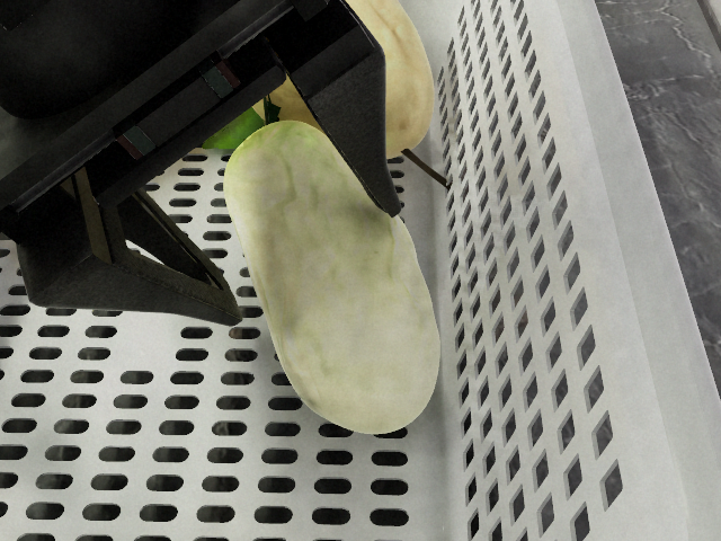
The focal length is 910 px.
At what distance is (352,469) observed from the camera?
25.8 centimetres

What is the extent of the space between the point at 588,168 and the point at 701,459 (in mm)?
78

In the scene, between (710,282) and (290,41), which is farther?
(710,282)

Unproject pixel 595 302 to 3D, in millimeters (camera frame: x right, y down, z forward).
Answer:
(46, 6, 179)

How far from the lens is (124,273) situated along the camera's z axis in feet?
0.730

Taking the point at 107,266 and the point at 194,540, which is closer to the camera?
the point at 107,266

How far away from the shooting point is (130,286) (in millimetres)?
229

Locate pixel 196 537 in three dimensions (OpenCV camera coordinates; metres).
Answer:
(-0.044, 0.072, 0.244)

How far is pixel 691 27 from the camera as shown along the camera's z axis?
0.448 metres

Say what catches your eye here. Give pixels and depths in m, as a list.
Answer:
- white plastic basket (656, 393): 0.151 m
- pale elongated vegetable (332, 321): 0.246 m

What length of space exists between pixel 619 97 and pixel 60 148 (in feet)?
0.413

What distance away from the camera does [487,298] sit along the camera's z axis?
25.2cm

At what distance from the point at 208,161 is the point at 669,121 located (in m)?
0.197

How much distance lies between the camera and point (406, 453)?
0.860ft

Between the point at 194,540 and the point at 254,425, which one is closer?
the point at 194,540

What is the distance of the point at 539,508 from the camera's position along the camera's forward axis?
0.188 m

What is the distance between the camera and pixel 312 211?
0.281 metres

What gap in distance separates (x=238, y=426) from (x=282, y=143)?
9.5 cm
